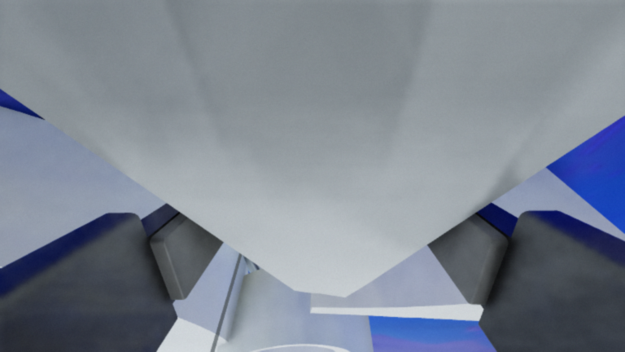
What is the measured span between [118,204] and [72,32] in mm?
218

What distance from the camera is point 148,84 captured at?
0.027m

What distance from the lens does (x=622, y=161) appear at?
195mm

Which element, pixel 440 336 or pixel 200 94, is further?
pixel 440 336

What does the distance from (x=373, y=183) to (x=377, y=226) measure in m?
0.014

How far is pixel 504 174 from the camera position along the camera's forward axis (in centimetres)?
3.7

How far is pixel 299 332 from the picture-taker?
0.902 feet

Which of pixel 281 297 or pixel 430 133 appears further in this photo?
pixel 281 297

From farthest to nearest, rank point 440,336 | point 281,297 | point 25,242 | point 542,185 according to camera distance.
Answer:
point 440,336 → point 281,297 → point 542,185 → point 25,242

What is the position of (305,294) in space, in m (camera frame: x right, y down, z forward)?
(-0.010, 0.178, 0.312)

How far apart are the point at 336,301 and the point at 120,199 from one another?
20.9cm

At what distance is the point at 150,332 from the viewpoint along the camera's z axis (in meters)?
0.042

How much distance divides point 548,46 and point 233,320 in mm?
403

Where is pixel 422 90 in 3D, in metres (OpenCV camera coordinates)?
(0.014, -0.011, 0.027)

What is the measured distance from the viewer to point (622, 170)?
20.2cm

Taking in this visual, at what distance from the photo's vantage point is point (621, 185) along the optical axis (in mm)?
215

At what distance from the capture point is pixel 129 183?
19.6cm
